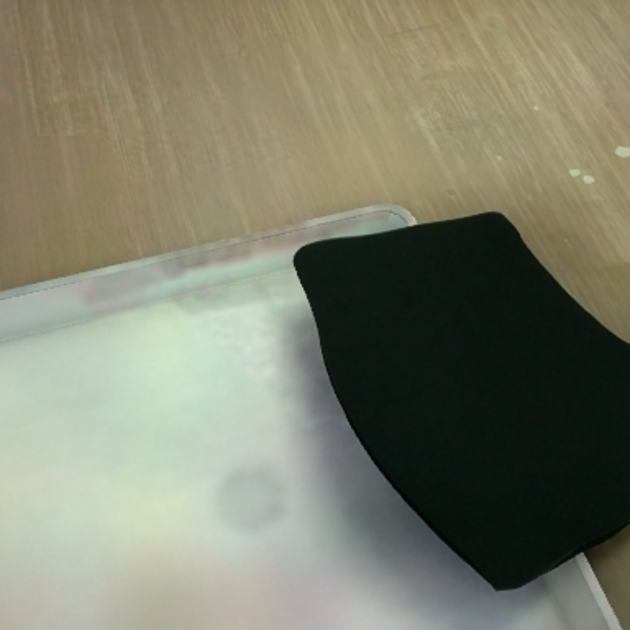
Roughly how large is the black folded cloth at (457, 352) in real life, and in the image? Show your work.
Actual span ~ 21.9 cm
Opposite edges: (341, 236), (629, 524)
Apparent span = sqrt((629 - 341)**2 + (524 - 236)**2) = 407 px
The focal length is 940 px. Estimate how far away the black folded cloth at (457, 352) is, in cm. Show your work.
Depth = focal length * actual span / apparent span = 940 * 21.9 / 407 = 50.6 cm
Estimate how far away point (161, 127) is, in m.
0.643
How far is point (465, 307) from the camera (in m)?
0.516
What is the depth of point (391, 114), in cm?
66.7
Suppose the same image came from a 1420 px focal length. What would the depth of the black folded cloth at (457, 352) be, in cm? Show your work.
Depth = focal length * actual span / apparent span = 1420 * 21.9 / 407 = 76.4 cm
